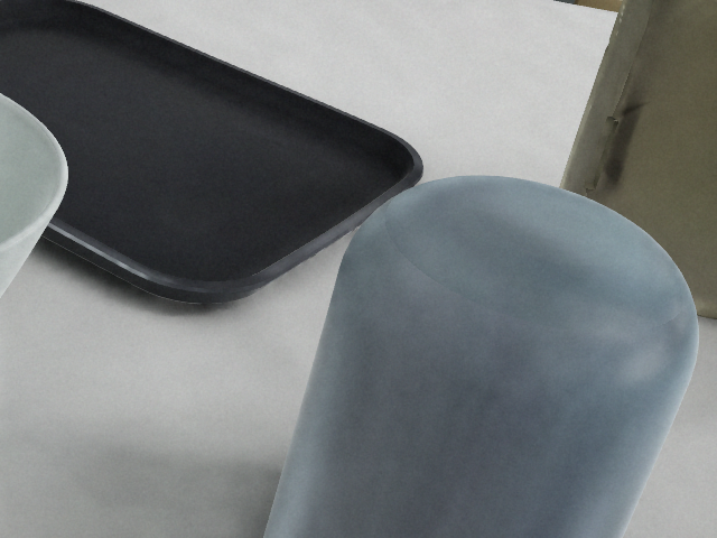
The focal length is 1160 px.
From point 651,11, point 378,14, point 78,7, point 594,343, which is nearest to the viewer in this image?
point 594,343

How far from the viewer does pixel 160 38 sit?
494mm

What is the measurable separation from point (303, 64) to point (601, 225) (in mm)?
340

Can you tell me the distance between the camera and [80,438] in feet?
0.93

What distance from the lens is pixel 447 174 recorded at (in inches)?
18.42

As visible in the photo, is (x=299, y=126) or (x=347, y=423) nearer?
(x=347, y=423)

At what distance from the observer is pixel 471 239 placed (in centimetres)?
20.5

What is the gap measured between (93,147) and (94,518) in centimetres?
18.6

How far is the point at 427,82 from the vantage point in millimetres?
556

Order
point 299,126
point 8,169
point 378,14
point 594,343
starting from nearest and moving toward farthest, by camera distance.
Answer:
point 594,343, point 8,169, point 299,126, point 378,14

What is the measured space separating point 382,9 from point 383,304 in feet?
1.52

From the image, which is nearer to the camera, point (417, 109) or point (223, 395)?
point (223, 395)

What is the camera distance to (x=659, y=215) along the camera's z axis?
39.0 cm

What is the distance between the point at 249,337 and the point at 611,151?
13.6 centimetres

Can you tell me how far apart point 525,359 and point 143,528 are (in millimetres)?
112

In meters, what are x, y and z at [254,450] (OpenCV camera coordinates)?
(-0.026, 0.046, 0.294)

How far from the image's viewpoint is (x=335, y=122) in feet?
1.52

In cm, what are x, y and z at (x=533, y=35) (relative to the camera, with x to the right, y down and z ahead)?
(10.0, -13.3, 66.1)

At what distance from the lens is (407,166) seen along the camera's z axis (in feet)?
1.44

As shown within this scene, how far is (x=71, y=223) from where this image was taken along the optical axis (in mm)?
366

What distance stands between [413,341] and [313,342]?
0.14m

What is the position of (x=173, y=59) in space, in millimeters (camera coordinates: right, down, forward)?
(-78, -88, 491)

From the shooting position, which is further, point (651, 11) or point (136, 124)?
point (136, 124)
